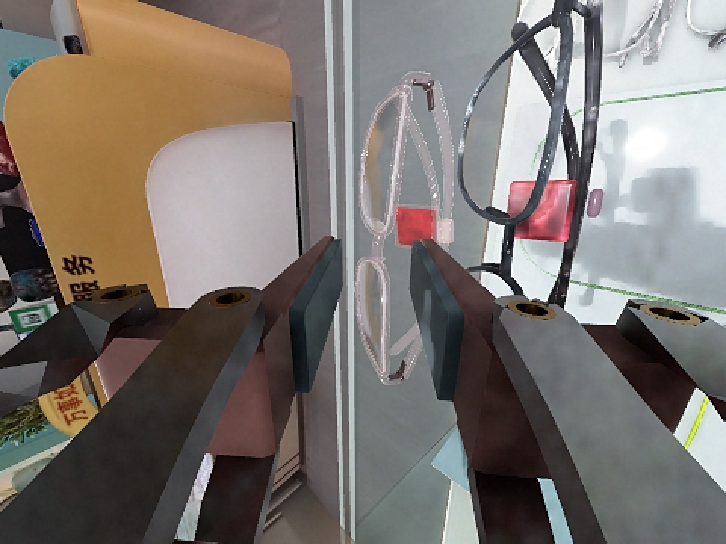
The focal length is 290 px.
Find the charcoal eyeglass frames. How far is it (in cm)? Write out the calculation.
Position in the image: (508, 108)
Opposite edges: (461, 134), (594, 156)
Apparent size = sqrt((594 - 461)**2 + (156 - 134)**2) = 135 px
Actual size ~ 4.6 cm
Depth = focal length * actual size / apparent size = 290 * 4.6 / 135 = 9.9 cm
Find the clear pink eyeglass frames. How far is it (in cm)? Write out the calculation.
Position in the image: (369, 293)
Opposite edges: (366, 226), (453, 230)
Apparent size = sqrt((453 - 366)**2 + (230 - 226)**2) = 87 px
Actual size ~ 4.1 cm
Depth = focal length * actual size / apparent size = 290 * 4.1 / 87 = 13.7 cm
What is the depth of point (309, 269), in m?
0.073
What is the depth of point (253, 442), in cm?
4.7
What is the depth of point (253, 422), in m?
0.046
